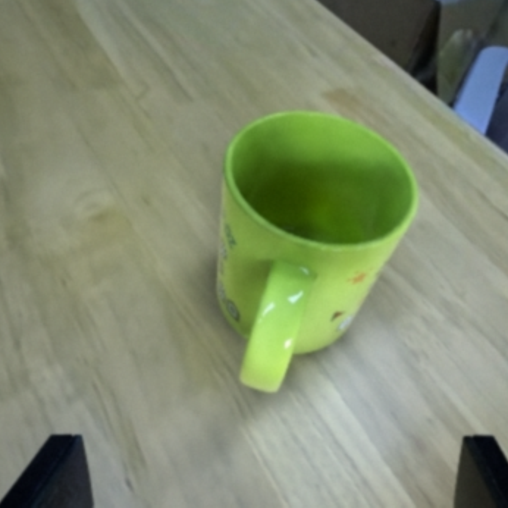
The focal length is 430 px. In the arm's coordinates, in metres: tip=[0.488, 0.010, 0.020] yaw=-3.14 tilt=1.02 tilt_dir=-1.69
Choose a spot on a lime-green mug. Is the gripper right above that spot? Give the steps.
Lime-green mug: pixel (303, 225)
Going straight down, the gripper lands at: (245, 489)
Error right in the image ≈ 0.022 m
Error up in the image ≈ 0.142 m
Image right, in the arm's axes = (cos(yaw), sin(yaw)) = (cos(-3.14), sin(-3.14)) = (-1.000, -0.002)
Image up, in the arm's axes = (-sin(yaw), cos(yaw)) = (0.002, -1.000)
Move = error right × image right + error up × image up = 0.022 × (-1.000, -0.002) + 0.142 × (0.002, -1.000) = (-0.022, -0.142) m
Target = tip + move = (0.488, 0.010) + (-0.022, -0.142) = (0.466, -0.132) m
Distance to move = √((-0.022)² + (-0.142)²) = 0.144 m
Lined up (within 0.02 m)? 0.144 ≥ 0.02, so no
